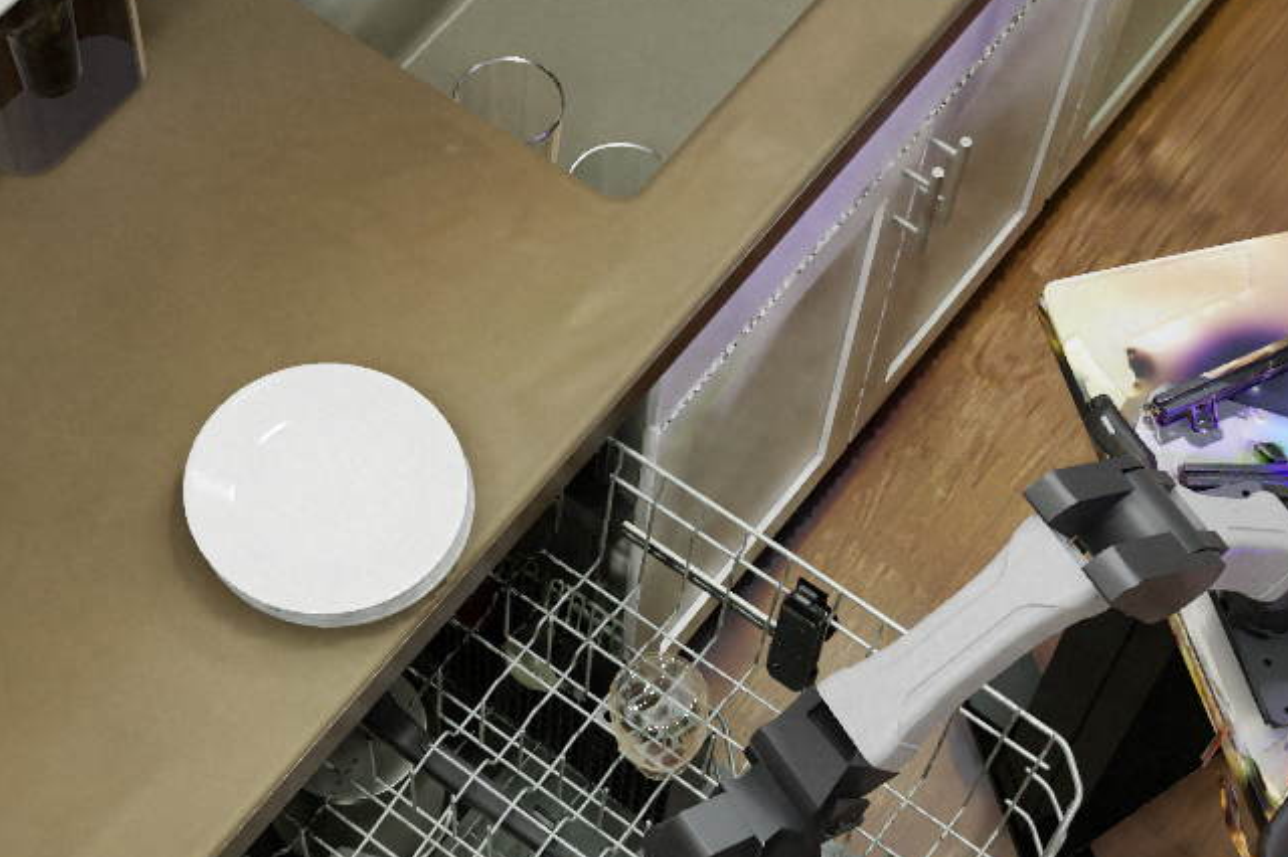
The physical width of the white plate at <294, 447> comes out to 0.20 meters.
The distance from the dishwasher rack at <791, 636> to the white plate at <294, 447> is 0.46 meters.
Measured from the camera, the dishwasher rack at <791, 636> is 2.00 meters away.
